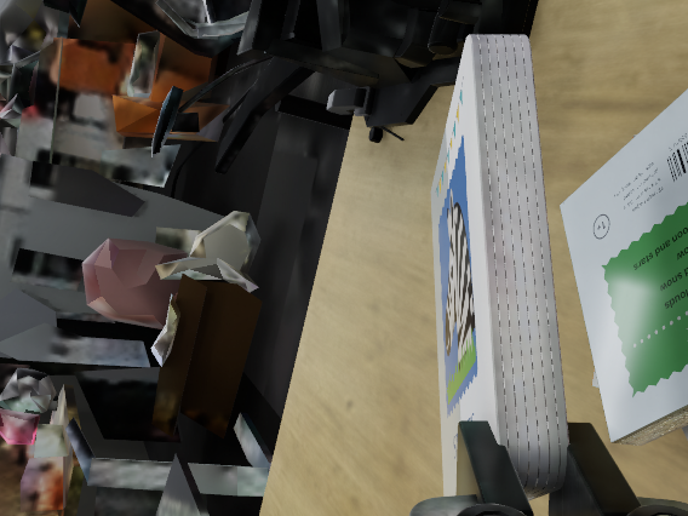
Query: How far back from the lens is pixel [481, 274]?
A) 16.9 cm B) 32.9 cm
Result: A
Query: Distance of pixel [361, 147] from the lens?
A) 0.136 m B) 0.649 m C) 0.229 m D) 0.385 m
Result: B
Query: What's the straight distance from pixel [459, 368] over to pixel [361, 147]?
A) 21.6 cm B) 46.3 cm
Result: B
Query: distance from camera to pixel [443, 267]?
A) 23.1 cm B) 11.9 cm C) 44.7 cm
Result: A
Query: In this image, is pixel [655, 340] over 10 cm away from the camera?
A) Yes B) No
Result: A
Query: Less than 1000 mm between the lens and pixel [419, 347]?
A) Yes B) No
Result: A
